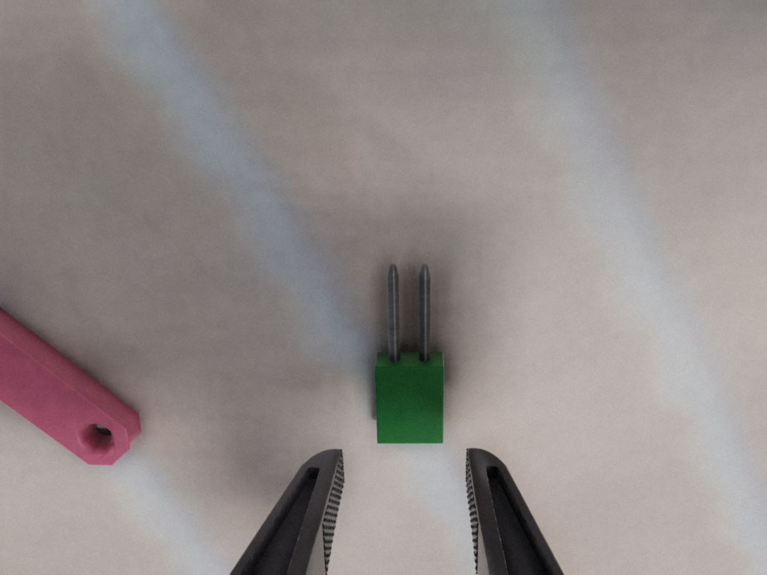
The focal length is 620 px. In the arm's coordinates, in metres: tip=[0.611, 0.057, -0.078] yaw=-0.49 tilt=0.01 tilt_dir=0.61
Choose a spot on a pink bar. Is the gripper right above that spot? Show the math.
Pink bar: pixel (40, 380)
Going straight down, the gripper lands at: (406, 416)
Gap right in the image ≈ -0.096 m
Gap up in the image ≈ 0.011 m
Image right, in the arm's axes = (cos(yaw), sin(yaw)) = (cos(-0.49), sin(-0.49)) = (0.882, -0.471)
Image up, in the arm's axes = (-sin(yaw), cos(yaw)) = (0.471, 0.882)
Move = gap right × image right + gap up × image up = -0.096 × (0.882, -0.471) + 0.011 × (0.471, 0.882) = (-0.079, 0.055) m
Target = tip + move = (0.611, 0.057) + (-0.079, 0.055) = (0.532, 0.112) m
Length of the move = √((-0.079)² + 0.055²) = 0.096 m
Lined up (within 0.02 m)? 0.096 ≥ 0.02, so no
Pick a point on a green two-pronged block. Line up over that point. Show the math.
Green two-pronged block: pixel (396, 378)
Going straight down, the gripper lands at: (406, 416)
Gap right in the image ≈ -0.003 m
Gap up in the image ≈ 0.012 m
Image right, in the arm's axes = (cos(yaw), sin(yaw)) = (cos(-0.49), sin(-0.49)) = (0.882, -0.471)
Image up, in the arm's axes = (-sin(yaw), cos(yaw)) = (0.471, 0.882)
Move = gap right × image right + gap up × image up = -0.003 × (0.882, -0.471) + 0.012 × (0.471, 0.882) = (0.003, 0.012) m
Target = tip + move = (0.611, 0.057) + (0.003, 0.012) = (0.614, 0.069) m
Length of the move = √(0.003² + 0.012²) = 0.012 m
Lined up to begin with (within 0.02 m)? 0.012 < 0.02, so yes
